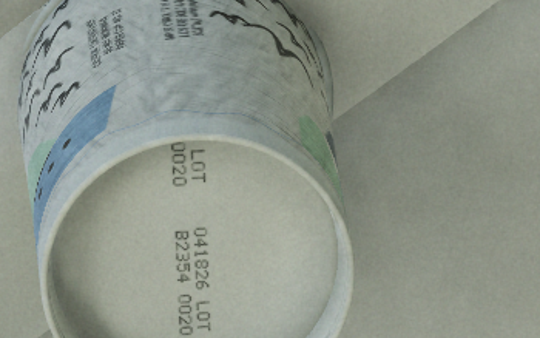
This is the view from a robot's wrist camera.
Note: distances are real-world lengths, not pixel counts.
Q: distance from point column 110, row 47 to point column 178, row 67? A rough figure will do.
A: 1 inch
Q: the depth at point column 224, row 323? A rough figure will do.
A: 10 inches
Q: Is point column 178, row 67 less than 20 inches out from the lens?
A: Yes
